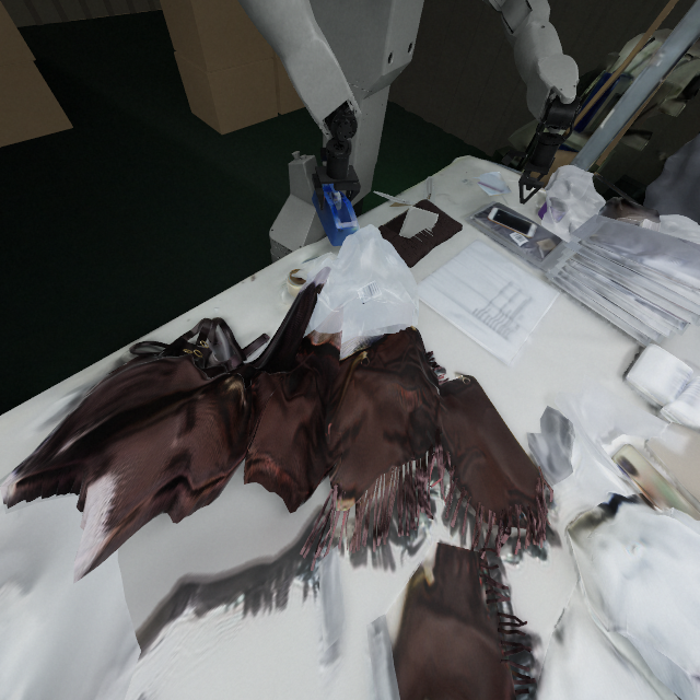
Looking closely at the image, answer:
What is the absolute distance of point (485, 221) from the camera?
101.6 centimetres

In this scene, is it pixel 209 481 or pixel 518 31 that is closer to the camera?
pixel 209 481

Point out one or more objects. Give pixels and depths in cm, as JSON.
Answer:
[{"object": "large plastic sleeve", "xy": [491, 288], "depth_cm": 89.8}]

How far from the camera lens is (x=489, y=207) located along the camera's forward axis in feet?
3.491

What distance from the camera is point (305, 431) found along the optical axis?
0.563 metres

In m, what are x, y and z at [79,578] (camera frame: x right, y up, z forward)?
(-0.371, -0.313, 0.413)

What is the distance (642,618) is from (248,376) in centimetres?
79.1

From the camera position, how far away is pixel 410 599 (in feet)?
1.722

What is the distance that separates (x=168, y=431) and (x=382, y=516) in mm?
409

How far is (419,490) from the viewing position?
0.610 m

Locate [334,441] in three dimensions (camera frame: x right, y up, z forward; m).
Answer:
(-0.032, -0.181, 0.598)

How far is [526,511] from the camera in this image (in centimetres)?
61.2

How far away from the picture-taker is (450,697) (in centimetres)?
44.2

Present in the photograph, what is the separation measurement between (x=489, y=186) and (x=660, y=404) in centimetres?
91.0

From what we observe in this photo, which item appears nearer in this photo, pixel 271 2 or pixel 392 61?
pixel 271 2

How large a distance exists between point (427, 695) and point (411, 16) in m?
1.501

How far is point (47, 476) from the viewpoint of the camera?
1.433 feet
